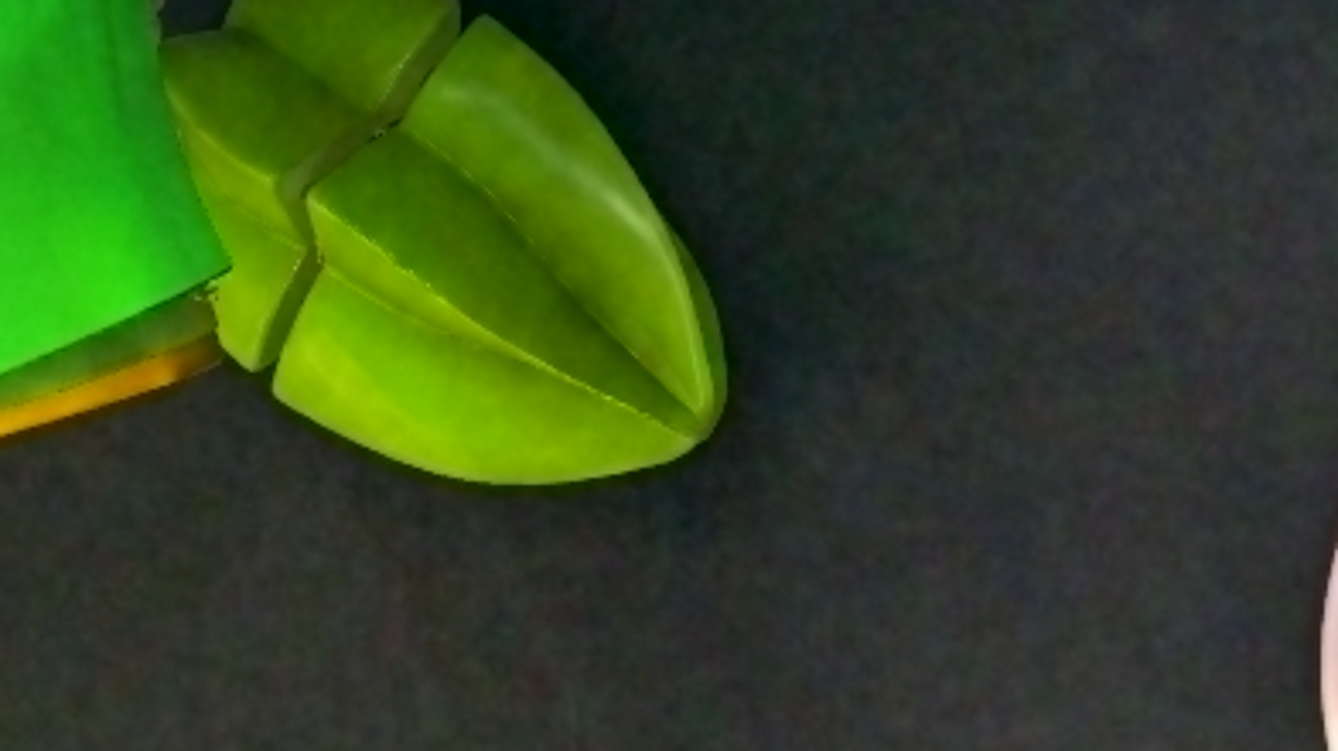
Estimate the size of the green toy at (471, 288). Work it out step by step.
True size: about 4.8 cm
Edges: (341, 160), (651, 464)
Size in the image = sqrt((651 - 341)^2 + (464 - 160)^2) = 434 px
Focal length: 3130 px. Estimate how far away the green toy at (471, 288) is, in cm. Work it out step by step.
Depth = focal length * true size / size in the image = 3130 * 4.8 / 434 = 34.6 cm
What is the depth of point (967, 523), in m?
0.37
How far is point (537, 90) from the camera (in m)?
0.35
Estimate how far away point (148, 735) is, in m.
0.42
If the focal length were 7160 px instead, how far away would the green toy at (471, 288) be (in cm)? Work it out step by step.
Depth = focal length * true size / size in the image = 7160 * 4.8 / 434 = 79.2 cm
